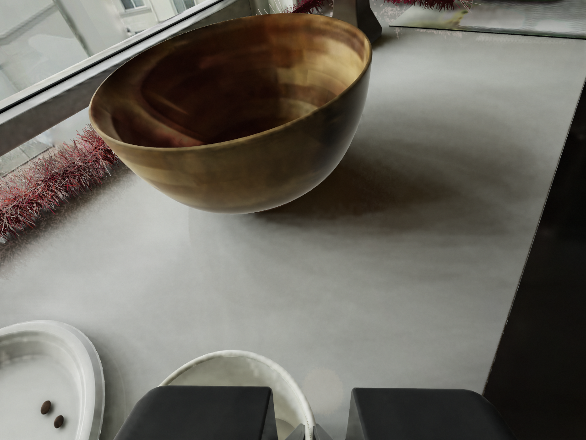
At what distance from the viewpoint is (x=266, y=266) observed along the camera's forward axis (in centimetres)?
32.9

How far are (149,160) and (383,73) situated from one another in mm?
477

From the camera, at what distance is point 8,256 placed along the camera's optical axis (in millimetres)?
399

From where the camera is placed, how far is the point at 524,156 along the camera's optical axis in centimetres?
37.6

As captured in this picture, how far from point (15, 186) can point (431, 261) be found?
53.4 centimetres

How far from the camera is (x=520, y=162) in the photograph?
0.371 m

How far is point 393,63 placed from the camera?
580 millimetres

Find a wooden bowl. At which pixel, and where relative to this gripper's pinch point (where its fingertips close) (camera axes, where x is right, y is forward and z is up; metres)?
(298, 103), offset (0.001, 0.329, 0.274)

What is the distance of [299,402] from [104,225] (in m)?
0.379

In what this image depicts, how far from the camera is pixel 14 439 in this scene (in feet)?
0.834

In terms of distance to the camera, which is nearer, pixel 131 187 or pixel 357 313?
pixel 357 313

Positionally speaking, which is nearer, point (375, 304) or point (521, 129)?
point (375, 304)

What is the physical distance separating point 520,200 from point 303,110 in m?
0.303

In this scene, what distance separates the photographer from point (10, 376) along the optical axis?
0.953ft

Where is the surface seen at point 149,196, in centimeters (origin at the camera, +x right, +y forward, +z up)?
(-20.5, 43.5, 3.4)

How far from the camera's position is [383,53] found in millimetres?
615

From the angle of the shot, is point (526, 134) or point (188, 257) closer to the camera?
point (188, 257)

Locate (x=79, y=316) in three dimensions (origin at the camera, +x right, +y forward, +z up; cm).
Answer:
(-22.8, 32.5, -10.2)
